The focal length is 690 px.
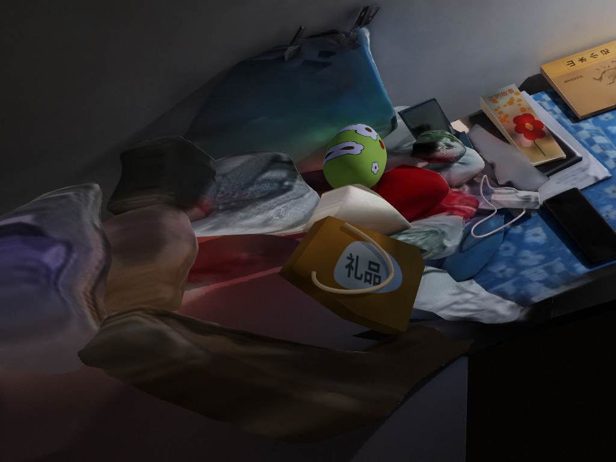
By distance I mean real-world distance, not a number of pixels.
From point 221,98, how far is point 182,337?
1.646 ft

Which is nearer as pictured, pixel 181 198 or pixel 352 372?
pixel 352 372

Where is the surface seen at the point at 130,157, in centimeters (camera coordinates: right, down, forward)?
(-30.6, -12.6, 119.1)

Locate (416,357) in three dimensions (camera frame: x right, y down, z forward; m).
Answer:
(0.165, 0.191, 1.044)

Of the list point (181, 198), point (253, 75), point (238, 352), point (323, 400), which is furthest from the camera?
point (253, 75)

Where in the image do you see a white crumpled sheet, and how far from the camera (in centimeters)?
[492, 309], 108.3 centimeters

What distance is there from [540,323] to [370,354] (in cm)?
26.5

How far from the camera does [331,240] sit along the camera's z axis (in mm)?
1037

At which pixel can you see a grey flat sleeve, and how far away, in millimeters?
[527, 177], 1237 millimeters

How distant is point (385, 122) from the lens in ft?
4.245

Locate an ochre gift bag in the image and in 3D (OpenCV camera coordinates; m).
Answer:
[355, 270], at (0.072, 0.060, 1.048)

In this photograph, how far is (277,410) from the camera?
0.886 meters

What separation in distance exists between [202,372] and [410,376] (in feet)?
1.004

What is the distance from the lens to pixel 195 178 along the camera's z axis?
1.154 m

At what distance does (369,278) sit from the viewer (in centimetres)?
105.9

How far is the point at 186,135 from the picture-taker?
1315mm

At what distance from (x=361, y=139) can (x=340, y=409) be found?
52.4 centimetres

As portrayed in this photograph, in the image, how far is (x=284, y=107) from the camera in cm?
127.9

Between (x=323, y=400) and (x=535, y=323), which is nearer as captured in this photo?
(x=323, y=400)

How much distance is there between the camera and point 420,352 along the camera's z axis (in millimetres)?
1053

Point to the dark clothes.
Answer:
[151,177]

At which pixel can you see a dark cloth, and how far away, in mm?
[126, 342], 905 mm
